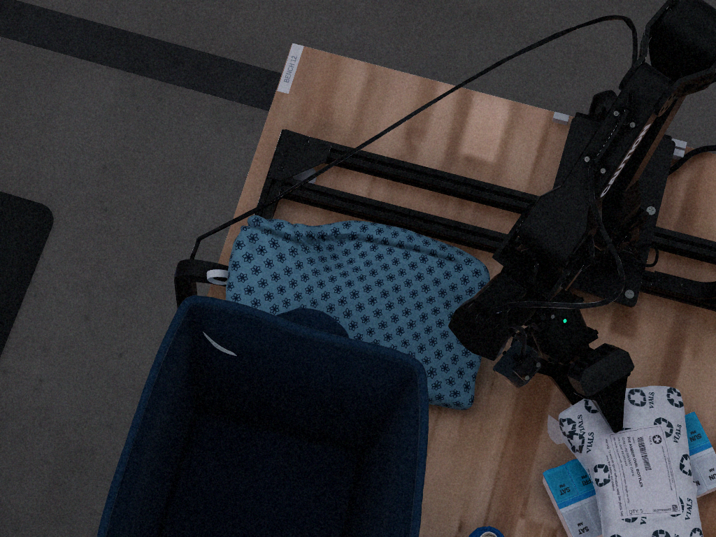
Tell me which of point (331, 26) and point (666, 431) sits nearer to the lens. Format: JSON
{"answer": "point (666, 431)"}
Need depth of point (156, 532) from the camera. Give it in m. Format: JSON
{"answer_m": 2.30}
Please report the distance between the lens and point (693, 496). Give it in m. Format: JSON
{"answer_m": 2.31}
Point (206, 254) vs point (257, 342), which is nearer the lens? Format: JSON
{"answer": "point (257, 342)"}
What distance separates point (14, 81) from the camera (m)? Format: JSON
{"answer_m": 3.49}
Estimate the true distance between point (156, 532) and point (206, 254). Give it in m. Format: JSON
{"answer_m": 1.13}
